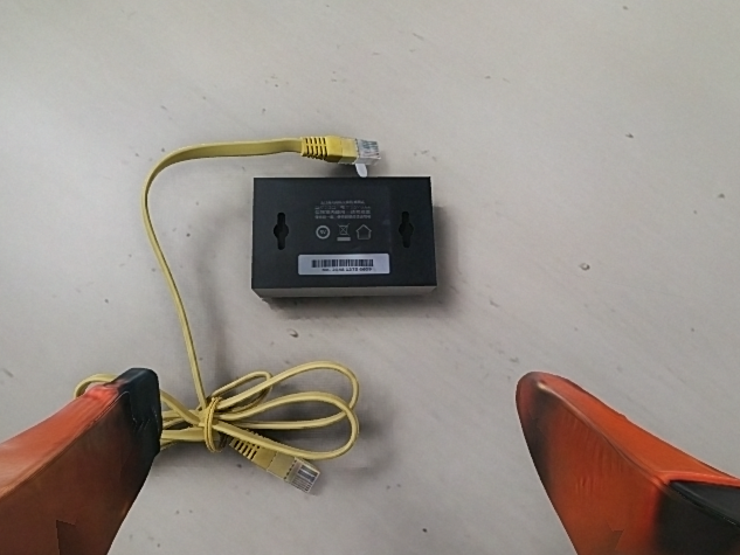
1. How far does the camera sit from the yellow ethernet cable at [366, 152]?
232 mm
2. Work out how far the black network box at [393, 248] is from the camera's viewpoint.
210 mm
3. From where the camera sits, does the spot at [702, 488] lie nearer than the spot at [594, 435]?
Yep
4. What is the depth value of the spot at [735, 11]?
278 mm
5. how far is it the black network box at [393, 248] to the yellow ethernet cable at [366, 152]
56 mm
